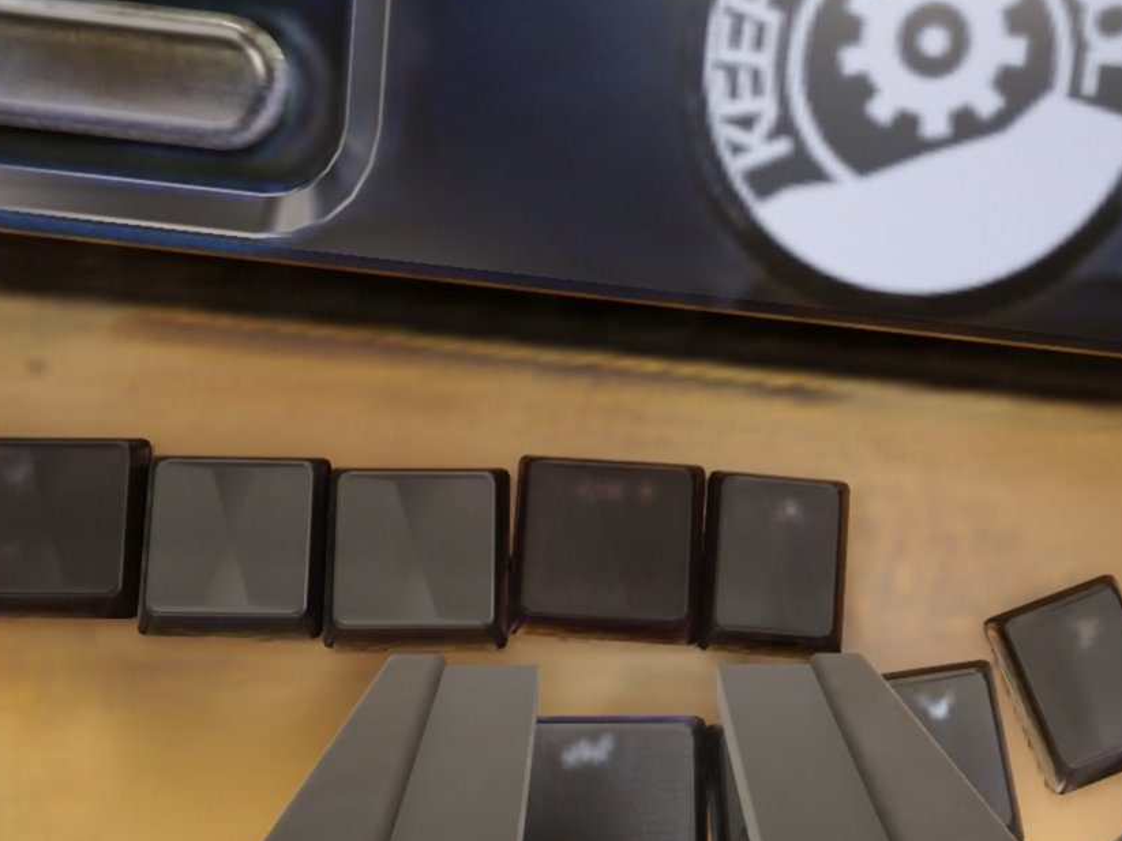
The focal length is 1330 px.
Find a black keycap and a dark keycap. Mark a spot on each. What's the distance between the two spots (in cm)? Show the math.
Black keycap: at (57, 521), depth ≈ 12.8 cm
Dark keycap: at (1089, 719), depth ≈ 12.5 cm
Offset across the image ≈ 10.0 cm
Depth offset = 12.8 - 12.5 = 0.3 cm
Total distance = sqrt(offset across the image^2 + depth offset^2) = sqrt(10.0^2 + 0.3^2) = 10.0 cm
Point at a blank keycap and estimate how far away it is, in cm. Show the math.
Pixel: (428, 532)
Edges: (325, 556), (509, 559)
Size in pixels = sqrt((509 - 325)^2 + (559 - 556)^2) = 184 px
Physical size ≈ 1.8 cm
Depth = focal length * physical size / size in pixels = 1330 * 1.8 / 184 = 13.0 cm
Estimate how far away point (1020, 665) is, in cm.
12.6
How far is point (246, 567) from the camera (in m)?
0.127
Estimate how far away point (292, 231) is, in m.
0.110
